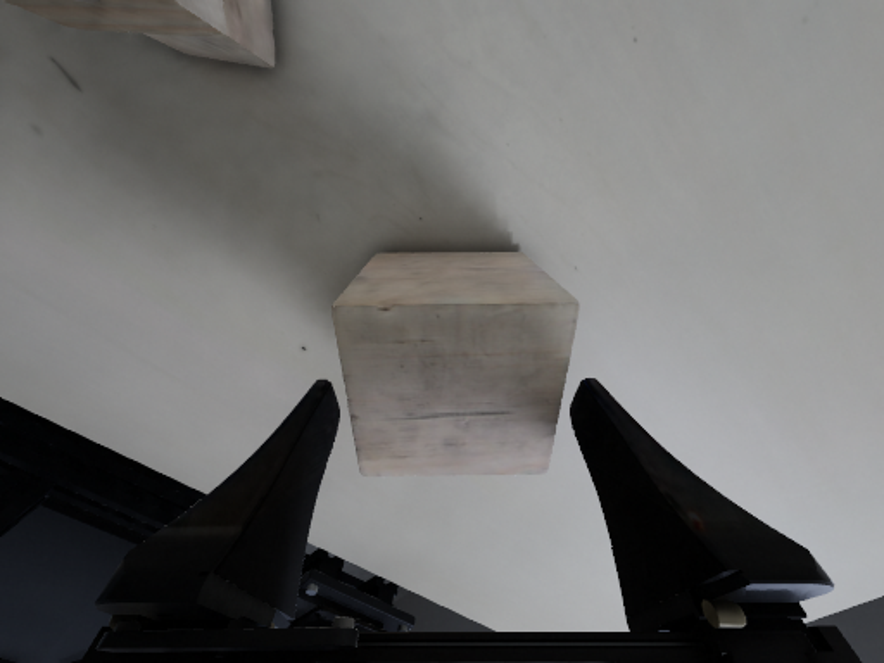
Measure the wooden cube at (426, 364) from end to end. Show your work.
Actual span ≈ 7.9 cm
Edges: (340, 364), (569, 364)
Apparent span = 569 − 340 = 229 px
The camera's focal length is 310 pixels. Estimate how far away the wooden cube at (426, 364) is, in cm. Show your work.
Distance from the camera = focal length × actual span / apparent span = 310 × 7.9 / 229 = 10.7 cm
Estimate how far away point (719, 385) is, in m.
0.210
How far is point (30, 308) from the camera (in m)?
0.183
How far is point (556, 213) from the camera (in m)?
0.162
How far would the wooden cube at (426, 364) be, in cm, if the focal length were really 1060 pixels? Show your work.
Distance from the camera = focal length × actual span / apparent span = 1060 × 7.9 / 229 = 36.6 cm
